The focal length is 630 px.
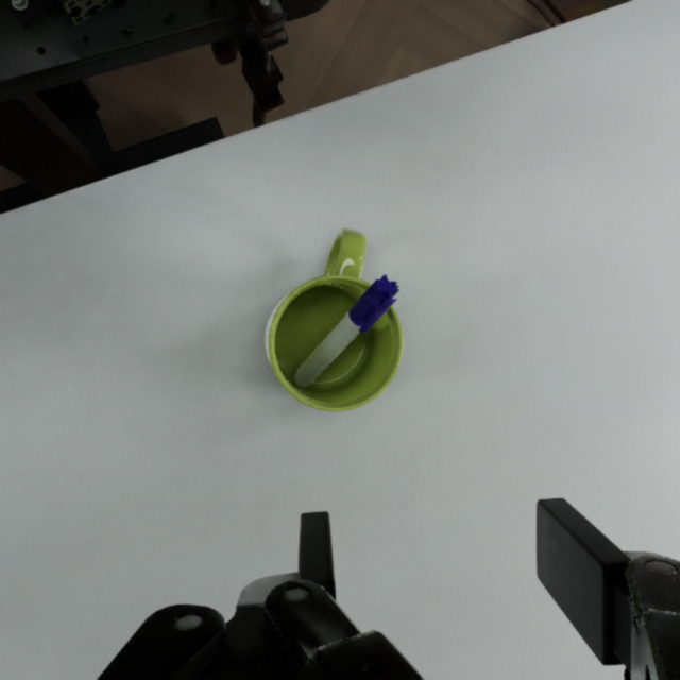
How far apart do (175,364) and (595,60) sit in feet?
1.368

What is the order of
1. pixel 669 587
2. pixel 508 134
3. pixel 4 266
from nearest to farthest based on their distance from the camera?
pixel 669 587 < pixel 4 266 < pixel 508 134

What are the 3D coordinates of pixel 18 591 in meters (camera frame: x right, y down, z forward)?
(-0.235, 0.183, 0.460)

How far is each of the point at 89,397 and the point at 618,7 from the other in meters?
0.523

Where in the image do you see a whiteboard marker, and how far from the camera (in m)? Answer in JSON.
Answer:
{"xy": [309, 371], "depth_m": 0.453}

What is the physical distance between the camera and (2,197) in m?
1.037

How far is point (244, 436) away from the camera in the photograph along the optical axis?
0.482m

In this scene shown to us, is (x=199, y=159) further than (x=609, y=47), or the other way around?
(x=609, y=47)

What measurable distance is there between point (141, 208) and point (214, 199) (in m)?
0.053

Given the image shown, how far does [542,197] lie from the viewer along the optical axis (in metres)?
0.513

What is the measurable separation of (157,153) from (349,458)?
77.4 centimetres

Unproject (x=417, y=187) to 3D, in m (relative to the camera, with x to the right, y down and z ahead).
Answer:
(0.061, -0.120, 0.497)

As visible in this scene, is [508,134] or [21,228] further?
[508,134]

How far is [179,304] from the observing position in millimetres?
472

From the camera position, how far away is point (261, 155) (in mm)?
478

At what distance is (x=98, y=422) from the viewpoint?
1.527 feet

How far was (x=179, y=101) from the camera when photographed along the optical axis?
3.810 feet

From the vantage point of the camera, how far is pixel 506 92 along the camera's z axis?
506mm
